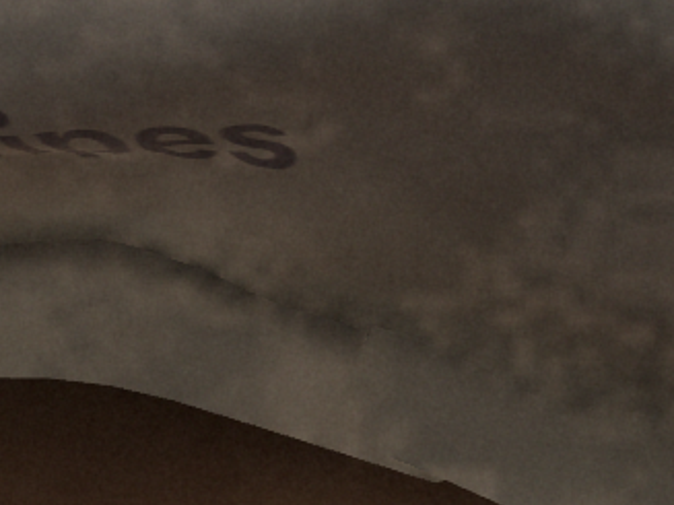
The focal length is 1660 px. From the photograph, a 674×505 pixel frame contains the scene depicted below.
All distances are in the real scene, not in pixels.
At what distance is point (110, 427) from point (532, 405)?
54 millimetres

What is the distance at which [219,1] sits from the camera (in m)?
0.080

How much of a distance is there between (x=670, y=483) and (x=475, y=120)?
0.108 feet

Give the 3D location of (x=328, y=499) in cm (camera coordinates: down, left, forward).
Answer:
(2.2, 0.1, 15.0)

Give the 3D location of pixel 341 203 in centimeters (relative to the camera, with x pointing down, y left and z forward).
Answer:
(-0.3, 0.0, 9.8)

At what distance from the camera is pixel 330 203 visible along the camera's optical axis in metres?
0.098

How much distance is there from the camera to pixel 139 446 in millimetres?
152

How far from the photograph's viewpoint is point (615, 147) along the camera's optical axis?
8.8 centimetres

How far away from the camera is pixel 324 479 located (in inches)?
5.91

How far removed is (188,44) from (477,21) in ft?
0.047

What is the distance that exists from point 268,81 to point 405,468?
0.125 ft

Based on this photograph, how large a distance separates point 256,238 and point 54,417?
5.4 centimetres

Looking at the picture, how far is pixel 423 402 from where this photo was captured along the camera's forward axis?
4.41 inches

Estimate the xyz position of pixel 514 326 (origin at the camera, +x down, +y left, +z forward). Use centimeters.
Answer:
(0.5, -1.1, 10.6)

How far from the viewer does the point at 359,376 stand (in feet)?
0.371

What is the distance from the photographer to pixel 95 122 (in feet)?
0.295

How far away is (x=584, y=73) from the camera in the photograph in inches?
3.23
